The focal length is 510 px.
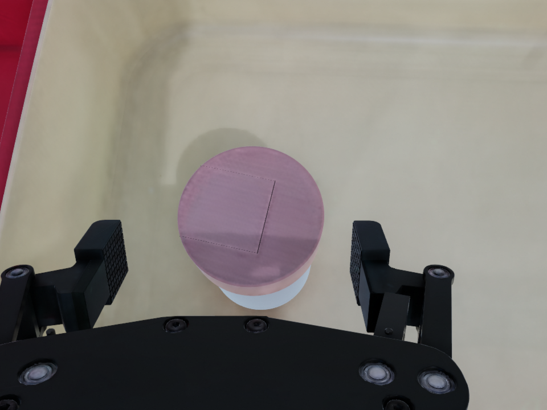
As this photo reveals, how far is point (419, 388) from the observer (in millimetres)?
86

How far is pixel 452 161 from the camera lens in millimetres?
263

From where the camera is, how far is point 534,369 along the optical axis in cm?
23.2

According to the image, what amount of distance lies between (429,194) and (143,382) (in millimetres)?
201

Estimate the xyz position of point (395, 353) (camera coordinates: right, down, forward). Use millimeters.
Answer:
(23, 28, 94)

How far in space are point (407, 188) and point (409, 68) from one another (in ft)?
0.23

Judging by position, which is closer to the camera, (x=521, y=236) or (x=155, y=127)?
(x=521, y=236)

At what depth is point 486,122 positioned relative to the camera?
10.60 inches

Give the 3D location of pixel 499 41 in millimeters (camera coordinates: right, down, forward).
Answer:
(125, -90, 280)

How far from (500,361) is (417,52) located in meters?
0.17

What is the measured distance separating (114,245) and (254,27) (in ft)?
0.59

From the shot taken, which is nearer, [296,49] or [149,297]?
[149,297]

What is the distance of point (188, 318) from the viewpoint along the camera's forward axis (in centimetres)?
10.5

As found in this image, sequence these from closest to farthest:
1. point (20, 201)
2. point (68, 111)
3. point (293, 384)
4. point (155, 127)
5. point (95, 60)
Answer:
point (293, 384)
point (20, 201)
point (68, 111)
point (95, 60)
point (155, 127)

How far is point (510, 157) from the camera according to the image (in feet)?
0.86

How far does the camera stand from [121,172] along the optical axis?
26.2cm

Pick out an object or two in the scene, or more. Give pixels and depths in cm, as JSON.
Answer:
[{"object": "pink cap", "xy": [243, 204], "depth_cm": 17.3}]

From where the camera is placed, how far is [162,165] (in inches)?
10.47
